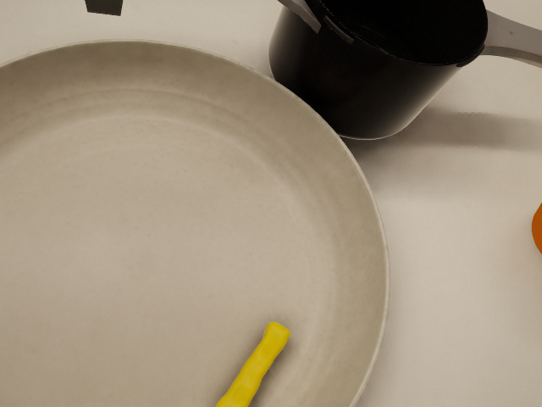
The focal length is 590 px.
**Question:** how far away is point (53, 32) from the camera in this shot
Give it in millimeters. Number only.
**Answer:** 371

**Question:** Would you say point (135, 42) or point (158, 13) is farther from the camera?
**Answer:** point (158, 13)

**Question:** Estimate, in the real 3D scene, the distance from point (133, 142) to point (158, 13). Give it in millimeters. Number only.
**Answer:** 106

**Question:** Not the pixel distance, the real one: how far is point (135, 42) from point (53, 32) (millimeters)? Number only.
**Answer:** 73

